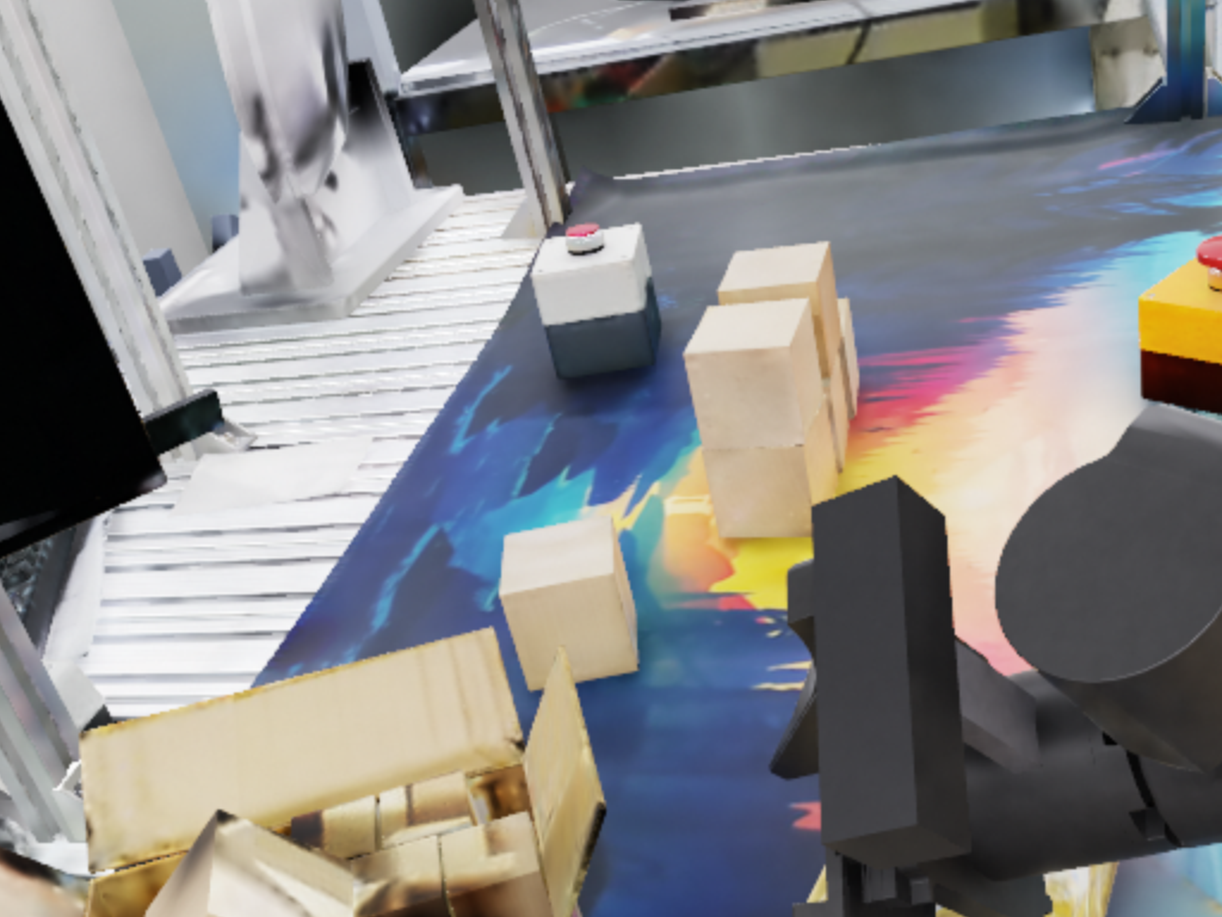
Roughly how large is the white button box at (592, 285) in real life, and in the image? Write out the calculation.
True span ≈ 10.5 cm
Opposite edges: (581, 224), (610, 372)
Span in pixels = √((610 − 581)² + (372 − 224)²) = 151 px
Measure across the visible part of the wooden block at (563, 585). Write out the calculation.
True span ≈ 8.2 cm
Opposite edges: (552, 525), (582, 680)
Span in pixels = √((582 − 552)² + (680 − 525)²) = 158 px
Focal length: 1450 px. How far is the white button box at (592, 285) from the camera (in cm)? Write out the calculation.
Distance from the camera = focal length × true span ÷ span in pixels = 1450 × 10.5 ÷ 151 = 100.8 cm
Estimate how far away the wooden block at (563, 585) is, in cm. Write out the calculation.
Distance from the camera = focal length × true span ÷ span in pixels = 1450 × 8.2 ÷ 158 = 75.3 cm
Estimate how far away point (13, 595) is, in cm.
86.8
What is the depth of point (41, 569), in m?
0.913
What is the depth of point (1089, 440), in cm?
83.4
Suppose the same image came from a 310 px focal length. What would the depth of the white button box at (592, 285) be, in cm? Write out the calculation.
Distance from the camera = focal length × true span ÷ span in pixels = 310 × 10.5 ÷ 151 = 21.6 cm
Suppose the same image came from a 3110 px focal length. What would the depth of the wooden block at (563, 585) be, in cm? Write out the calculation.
Distance from the camera = focal length × true span ÷ span in pixels = 3110 × 8.2 ÷ 158 = 161.4 cm
